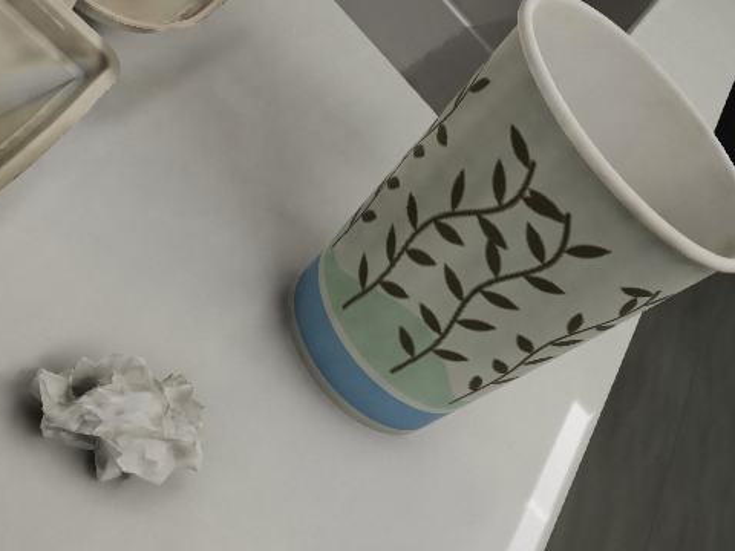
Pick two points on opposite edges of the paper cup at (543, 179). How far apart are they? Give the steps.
Physical size ≈ 13.2 cm
Opposite edges: (286, 305), (693, 106)
Size in pixels = √((693 − 286)² + (305 − 106)²) = 453 px
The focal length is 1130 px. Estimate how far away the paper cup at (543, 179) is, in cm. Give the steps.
Distance from the camera = focal length × physical size / size in pixels = 1130 × 13.2 / 453 = 32.9 cm
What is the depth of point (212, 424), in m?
0.291
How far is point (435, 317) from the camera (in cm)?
29.7
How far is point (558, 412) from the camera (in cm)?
41.0
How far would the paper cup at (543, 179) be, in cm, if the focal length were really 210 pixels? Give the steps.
Distance from the camera = focal length × physical size / size in pixels = 210 × 13.2 / 453 = 6.1 cm
